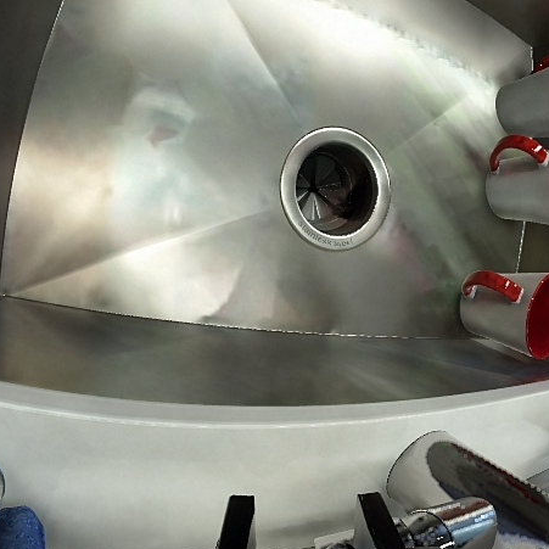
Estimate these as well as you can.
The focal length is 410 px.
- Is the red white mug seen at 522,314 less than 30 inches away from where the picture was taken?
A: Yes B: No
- A
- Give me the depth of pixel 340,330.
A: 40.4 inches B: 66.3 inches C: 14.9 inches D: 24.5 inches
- C
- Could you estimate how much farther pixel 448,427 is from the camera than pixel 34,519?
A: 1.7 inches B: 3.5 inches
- B
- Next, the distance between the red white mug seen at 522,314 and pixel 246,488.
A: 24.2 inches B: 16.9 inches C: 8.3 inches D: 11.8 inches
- D
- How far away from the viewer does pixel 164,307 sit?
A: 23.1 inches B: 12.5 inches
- B
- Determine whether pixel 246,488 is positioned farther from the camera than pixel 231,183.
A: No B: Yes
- A
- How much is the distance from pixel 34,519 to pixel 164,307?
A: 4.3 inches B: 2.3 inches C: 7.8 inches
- C
